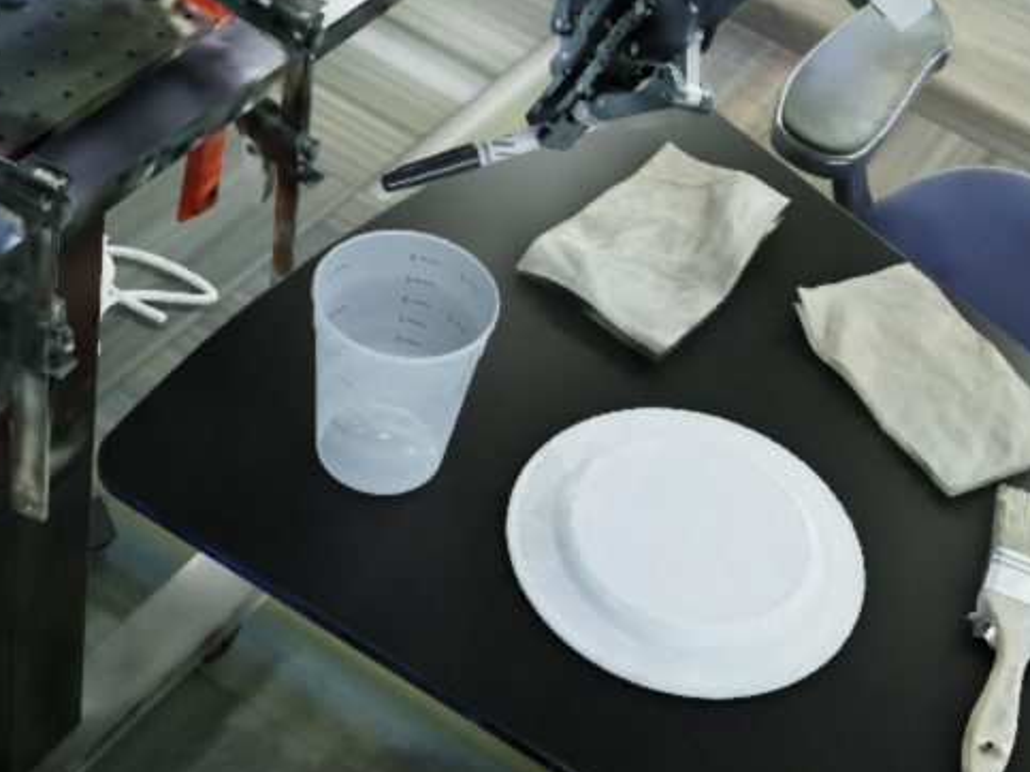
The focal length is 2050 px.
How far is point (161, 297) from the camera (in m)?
2.095
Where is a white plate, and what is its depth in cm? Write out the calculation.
Location: (670, 506)
Opposite edges: (510, 553), (860, 553)
Apparent size = 860 - 510 = 350 px
Actual size ≈ 18.9 cm
Distance from the camera = focal length · actual size / apparent size = 2050 · 18.9 / 350 = 110.7 cm
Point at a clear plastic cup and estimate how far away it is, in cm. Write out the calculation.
Location: (399, 419)
Opposite edges: (405, 230), (405, 490)
Apparent size = 490 - 230 = 260 px
Actual size ≈ 13.4 cm
Distance from the camera = focal length · actual size / apparent size = 2050 · 13.4 / 260 = 105.7 cm
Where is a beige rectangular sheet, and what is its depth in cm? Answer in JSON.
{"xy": [674, 280], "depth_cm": 122.9}
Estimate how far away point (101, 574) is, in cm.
183.4
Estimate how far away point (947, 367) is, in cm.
121.5
